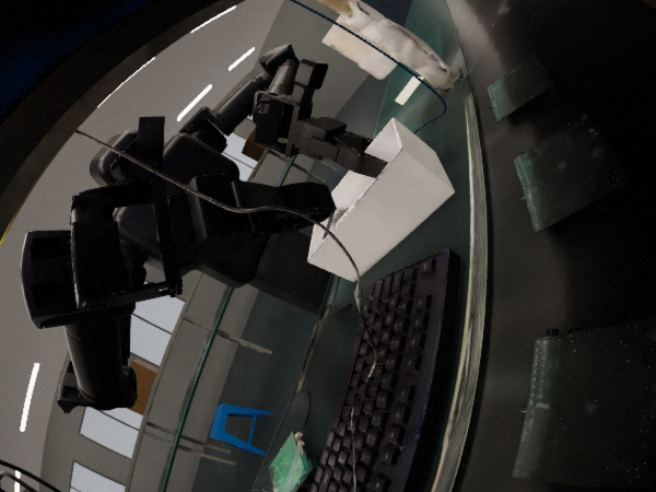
The distance of the white post padding near [391, 34] from the spot at pixel [90, 282] is about 53.3 cm.
Of the green circuit board near [525, 81] and the white post padding near [391, 34], the camera is farther from the white post padding.
The depth of the spot at pixel [399, 208] is 34.9 cm.
From the green circuit board near [525, 81] to the spot at pixel [535, 114] it is 4.5 cm.
